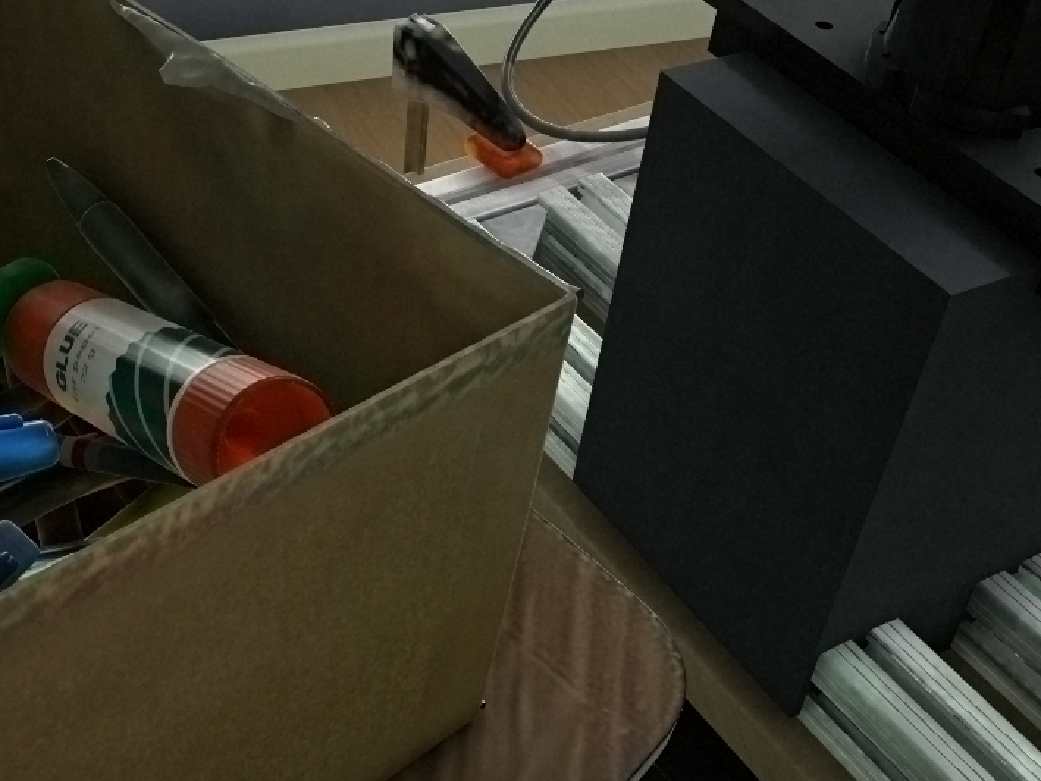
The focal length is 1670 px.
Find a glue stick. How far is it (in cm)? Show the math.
Position in the image: (141, 370)
Edges: (155, 460), (208, 338)
Span in pixels = sqrt((208 - 155)^2 + (460 - 338)^2) = 133 px
True span: about 2.5 cm
Depth = focal length * true span / span in pixels = 1670 * 2.5 / 133 = 31.4 cm
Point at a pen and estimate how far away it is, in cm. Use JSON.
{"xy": [150, 275], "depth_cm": 35.7}
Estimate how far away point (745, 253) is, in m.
0.555
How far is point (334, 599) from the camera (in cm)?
27.4
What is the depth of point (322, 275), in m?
0.326
